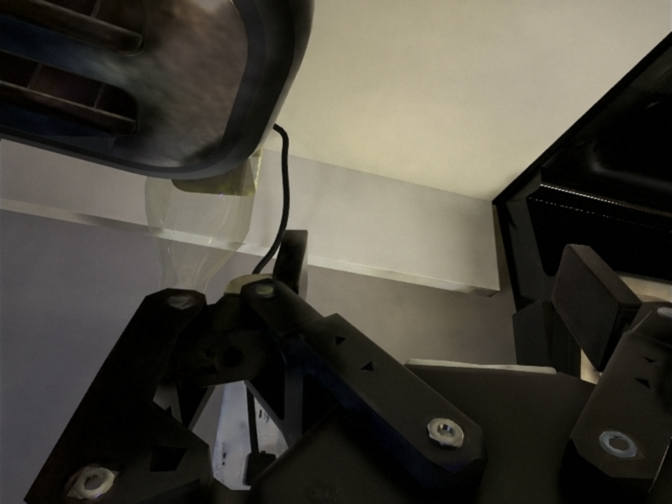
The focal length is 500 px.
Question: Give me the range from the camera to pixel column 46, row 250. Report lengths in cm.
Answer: I'd estimate 43.9 cm.

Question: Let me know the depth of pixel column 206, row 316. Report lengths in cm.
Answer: About 11.4 cm.

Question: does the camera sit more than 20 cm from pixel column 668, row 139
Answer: Yes

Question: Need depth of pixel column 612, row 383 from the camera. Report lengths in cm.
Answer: Depth: 8.7 cm.

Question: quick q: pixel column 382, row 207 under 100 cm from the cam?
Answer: Yes

